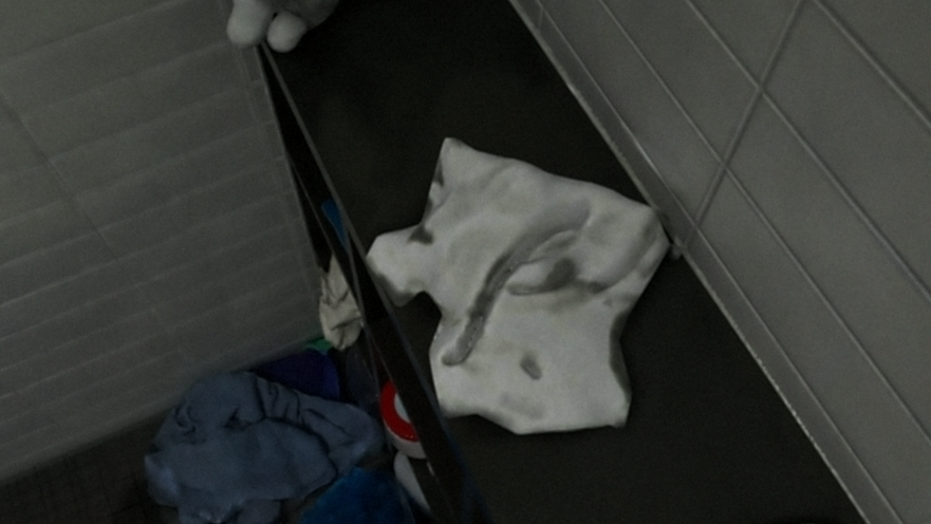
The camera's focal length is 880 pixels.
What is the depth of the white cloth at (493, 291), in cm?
62.8
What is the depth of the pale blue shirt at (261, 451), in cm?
150.4
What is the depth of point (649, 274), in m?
0.604
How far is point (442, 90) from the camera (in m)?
0.726
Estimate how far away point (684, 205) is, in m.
0.619
